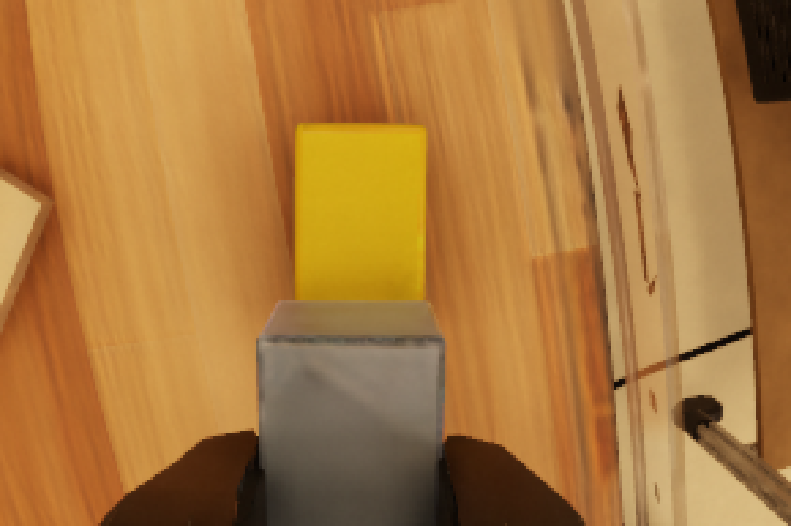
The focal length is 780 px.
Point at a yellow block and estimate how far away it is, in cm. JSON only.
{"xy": [339, 252], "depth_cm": 16.8}
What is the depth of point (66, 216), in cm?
19.6
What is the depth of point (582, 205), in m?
0.197
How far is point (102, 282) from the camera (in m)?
0.197
